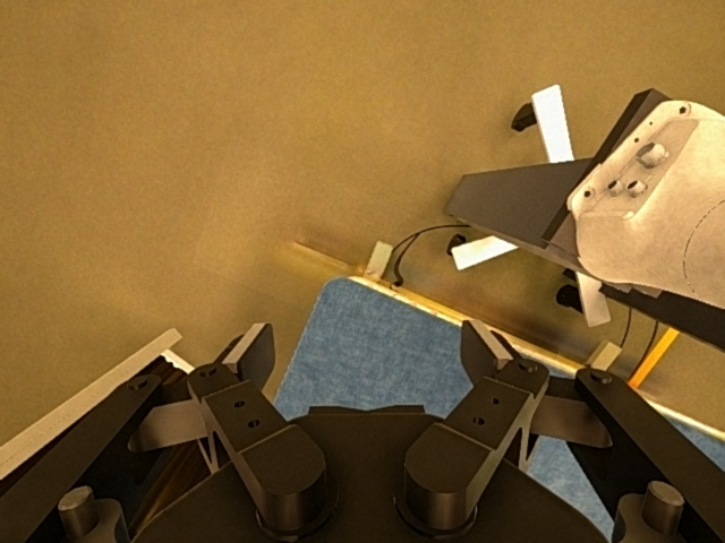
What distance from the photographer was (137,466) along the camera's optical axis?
9.2cm

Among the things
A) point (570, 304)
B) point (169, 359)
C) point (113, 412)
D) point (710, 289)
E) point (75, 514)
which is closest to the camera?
point (75, 514)

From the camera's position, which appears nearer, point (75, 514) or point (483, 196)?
point (75, 514)

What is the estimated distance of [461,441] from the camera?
6.3 cm

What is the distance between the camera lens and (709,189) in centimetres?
29.8

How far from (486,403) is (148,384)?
0.096 m

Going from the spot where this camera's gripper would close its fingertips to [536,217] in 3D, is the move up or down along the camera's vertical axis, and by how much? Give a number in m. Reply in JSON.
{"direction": "up", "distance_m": 0.116}

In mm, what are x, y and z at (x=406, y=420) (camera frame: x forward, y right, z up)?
(81, 11, -37)

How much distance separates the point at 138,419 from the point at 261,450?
48mm

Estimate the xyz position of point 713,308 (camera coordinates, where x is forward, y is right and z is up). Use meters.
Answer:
(0.688, 0.741, -0.078)

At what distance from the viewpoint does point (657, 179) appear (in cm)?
34.0

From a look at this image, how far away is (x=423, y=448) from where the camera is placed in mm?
61

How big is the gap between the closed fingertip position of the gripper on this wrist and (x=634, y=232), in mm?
345

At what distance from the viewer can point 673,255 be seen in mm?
303

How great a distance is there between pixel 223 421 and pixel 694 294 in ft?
1.348

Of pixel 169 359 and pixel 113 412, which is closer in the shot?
pixel 113 412

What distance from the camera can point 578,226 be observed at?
41.7 centimetres

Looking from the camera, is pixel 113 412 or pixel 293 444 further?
pixel 113 412

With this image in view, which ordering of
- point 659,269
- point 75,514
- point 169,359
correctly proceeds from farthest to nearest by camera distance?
point 169,359 > point 659,269 > point 75,514

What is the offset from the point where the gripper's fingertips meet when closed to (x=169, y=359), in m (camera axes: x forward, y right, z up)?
(1.037, -0.709, -0.291)

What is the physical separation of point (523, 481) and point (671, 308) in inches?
39.08

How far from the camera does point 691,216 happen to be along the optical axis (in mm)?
294

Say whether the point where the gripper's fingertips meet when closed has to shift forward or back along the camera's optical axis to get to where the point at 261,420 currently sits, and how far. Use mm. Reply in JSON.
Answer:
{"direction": "back", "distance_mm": 80}

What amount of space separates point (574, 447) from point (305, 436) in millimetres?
84

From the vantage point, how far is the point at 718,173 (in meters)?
0.308

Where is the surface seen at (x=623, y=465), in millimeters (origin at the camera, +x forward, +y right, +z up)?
(75, 60, -45)
